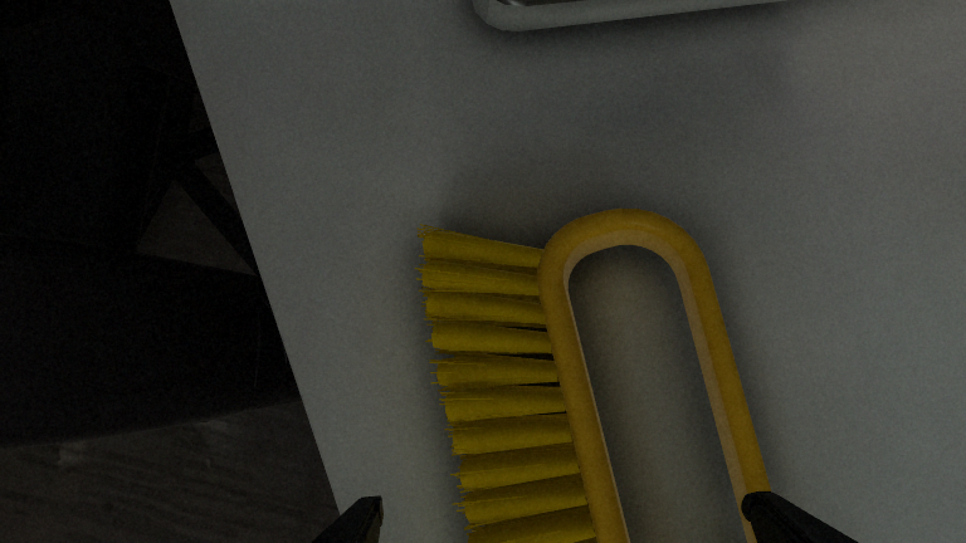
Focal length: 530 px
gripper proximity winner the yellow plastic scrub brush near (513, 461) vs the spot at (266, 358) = the yellow plastic scrub brush near (513, 461)
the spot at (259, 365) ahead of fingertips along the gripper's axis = 18.4 cm
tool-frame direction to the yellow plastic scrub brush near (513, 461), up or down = down
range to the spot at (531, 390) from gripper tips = 4.1 cm
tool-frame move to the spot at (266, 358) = 13.7 cm left / 10.4 cm down / 18.9 cm forward
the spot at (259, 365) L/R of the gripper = left
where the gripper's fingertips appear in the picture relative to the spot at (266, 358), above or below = below
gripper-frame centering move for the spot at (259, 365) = 13.9 cm left / 10.5 cm down
